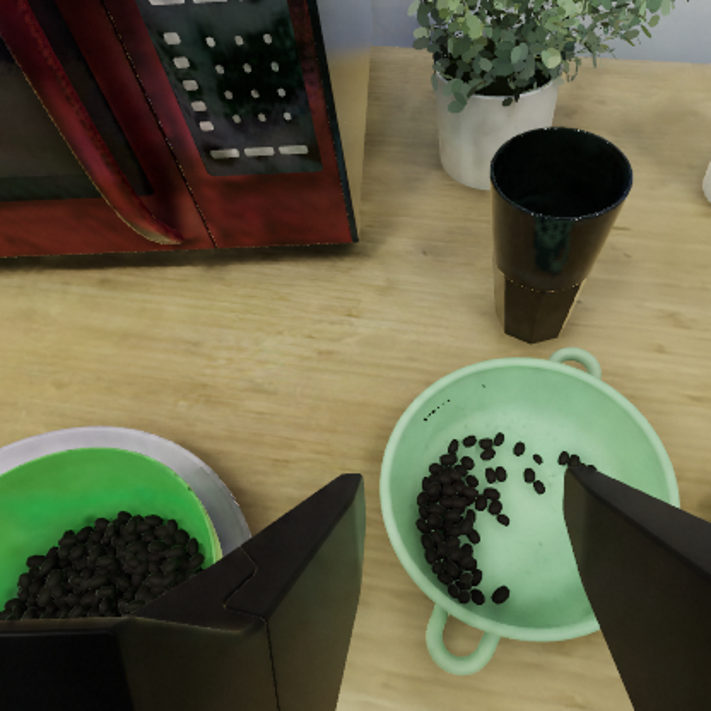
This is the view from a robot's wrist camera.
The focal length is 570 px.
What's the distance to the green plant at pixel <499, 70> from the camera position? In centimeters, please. Approx. 38.1 cm
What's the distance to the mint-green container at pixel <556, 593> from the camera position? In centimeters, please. Approx. 30.3 cm
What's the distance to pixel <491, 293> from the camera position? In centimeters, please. Approx. 43.1 cm
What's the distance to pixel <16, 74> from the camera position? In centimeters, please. Approx. 35.6 cm
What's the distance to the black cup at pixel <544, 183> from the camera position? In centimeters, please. Approx. 35.5 cm
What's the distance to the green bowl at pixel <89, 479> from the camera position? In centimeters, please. Approx. 33.9 cm
